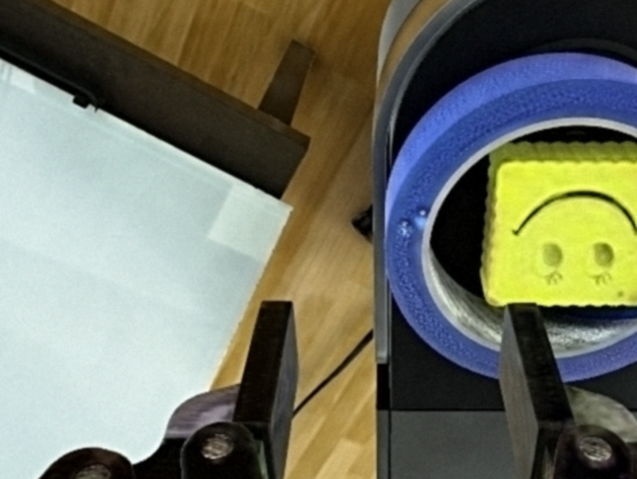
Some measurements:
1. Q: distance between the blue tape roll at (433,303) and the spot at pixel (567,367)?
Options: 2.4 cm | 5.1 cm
5.1 cm
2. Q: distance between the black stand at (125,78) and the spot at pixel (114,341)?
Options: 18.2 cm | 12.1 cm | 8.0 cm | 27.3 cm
12.1 cm
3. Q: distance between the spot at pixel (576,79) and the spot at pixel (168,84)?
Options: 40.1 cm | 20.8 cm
20.8 cm
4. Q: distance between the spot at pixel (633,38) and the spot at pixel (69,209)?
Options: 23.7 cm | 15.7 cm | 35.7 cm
23.7 cm
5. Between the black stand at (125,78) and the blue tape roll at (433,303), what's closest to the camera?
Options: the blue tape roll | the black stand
the blue tape roll
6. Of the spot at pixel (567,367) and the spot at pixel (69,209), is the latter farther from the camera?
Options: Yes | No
Yes
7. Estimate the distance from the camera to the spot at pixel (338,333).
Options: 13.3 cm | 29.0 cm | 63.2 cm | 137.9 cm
63.2 cm
